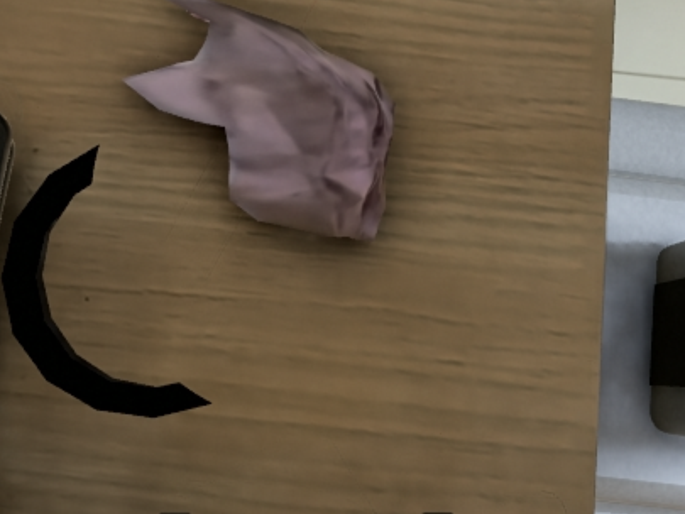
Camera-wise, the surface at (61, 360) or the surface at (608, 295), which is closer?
the surface at (61, 360)

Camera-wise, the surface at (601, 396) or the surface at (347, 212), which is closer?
the surface at (347, 212)

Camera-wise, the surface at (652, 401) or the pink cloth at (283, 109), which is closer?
the pink cloth at (283, 109)

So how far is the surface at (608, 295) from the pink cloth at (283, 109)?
52cm

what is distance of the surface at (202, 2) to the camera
26cm

